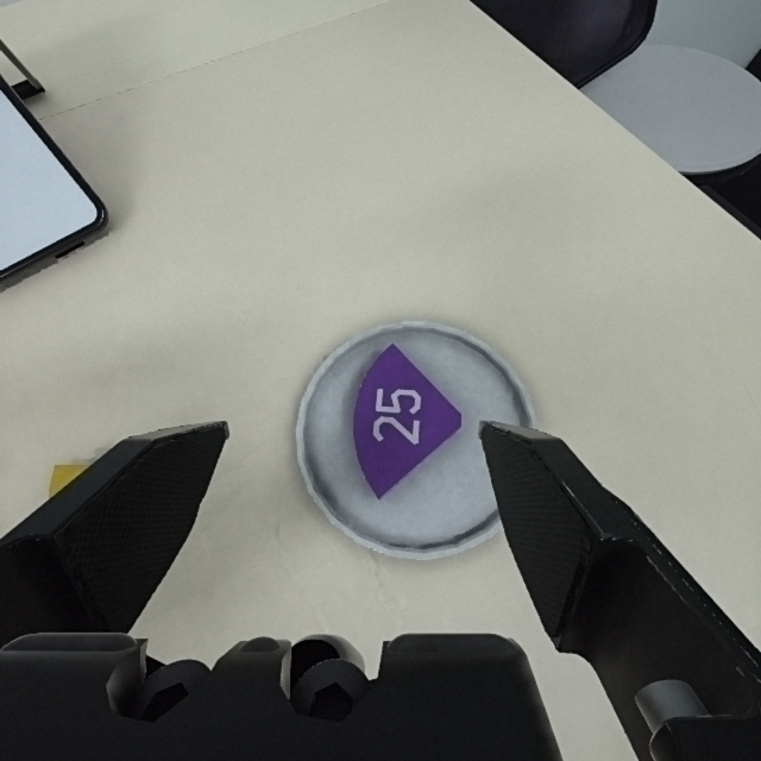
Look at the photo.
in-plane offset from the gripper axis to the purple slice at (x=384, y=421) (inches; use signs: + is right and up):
[0.4, -1.0]
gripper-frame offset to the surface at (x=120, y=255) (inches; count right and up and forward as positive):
[-6.5, 1.5, 6.1]
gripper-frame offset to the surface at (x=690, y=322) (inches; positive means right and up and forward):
[7.1, 0.3, 3.9]
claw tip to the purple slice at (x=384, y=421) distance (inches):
2.2
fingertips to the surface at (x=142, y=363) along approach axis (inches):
3.8
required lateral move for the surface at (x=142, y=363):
left
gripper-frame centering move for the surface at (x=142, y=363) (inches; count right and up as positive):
[-5.1, -0.6]
